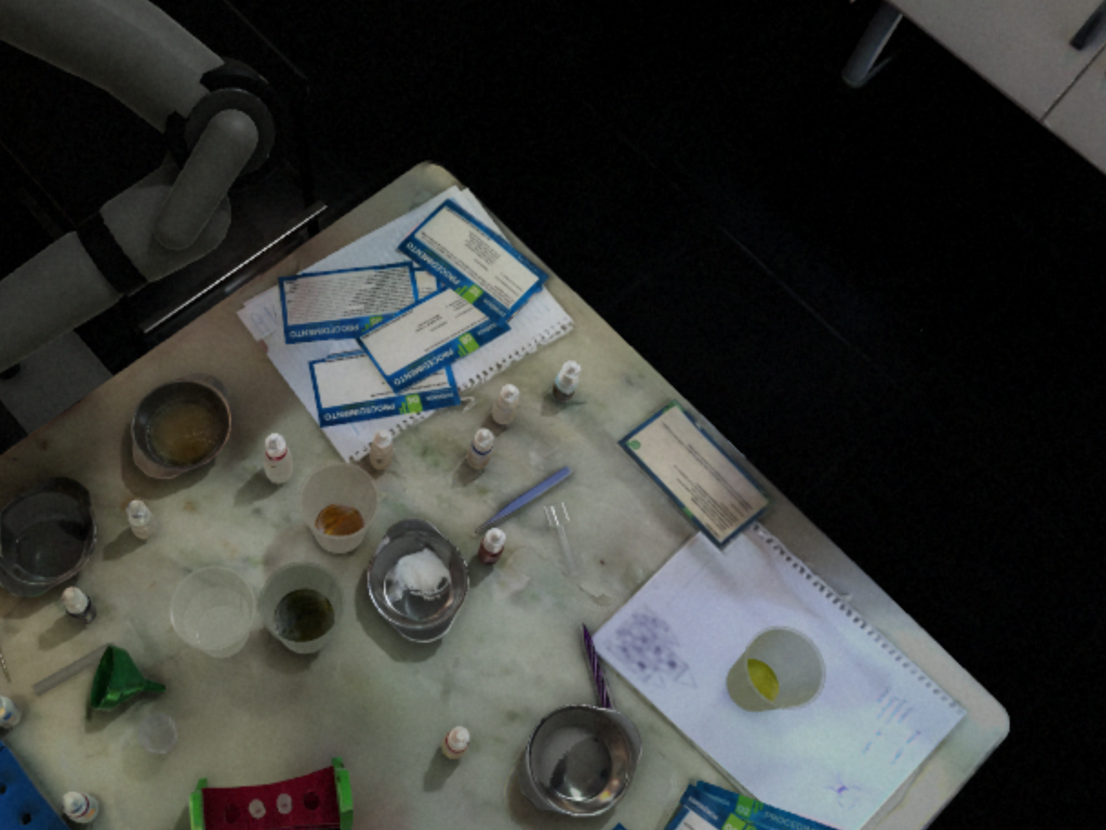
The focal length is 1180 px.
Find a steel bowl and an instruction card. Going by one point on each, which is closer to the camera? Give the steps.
Steel bowl: pixel (590, 776), depth: about 102.5 cm
Instruction card: pixel (466, 263), depth: about 122.8 cm
Comparison: 102.5 < 122.8
Answer: steel bowl
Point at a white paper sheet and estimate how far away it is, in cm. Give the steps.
Location: (848, 743)
Edges: (660, 571), (896, 788)
Apparent size = sqrt((896 - 660)^2 + (788 - 571)^2) = 321 px
Physical size: about 27.4 cm
Depth = focal length * physical size / apparent size = 1180 * 27.4 / 321 = 100.7 cm
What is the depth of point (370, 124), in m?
2.275
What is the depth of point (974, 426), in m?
2.097
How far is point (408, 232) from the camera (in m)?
1.242
